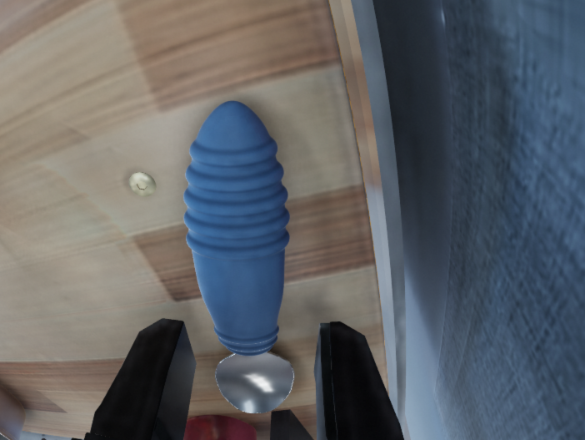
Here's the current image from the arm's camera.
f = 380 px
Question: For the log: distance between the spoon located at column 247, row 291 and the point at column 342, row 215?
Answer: 31 millimeters

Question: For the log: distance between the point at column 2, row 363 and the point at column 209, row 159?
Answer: 184 millimeters

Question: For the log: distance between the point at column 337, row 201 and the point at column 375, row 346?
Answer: 72 millimeters

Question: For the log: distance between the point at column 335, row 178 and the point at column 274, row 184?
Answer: 19 millimeters

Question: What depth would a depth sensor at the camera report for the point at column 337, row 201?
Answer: 96 millimeters

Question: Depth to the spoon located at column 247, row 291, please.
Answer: 89 millimeters

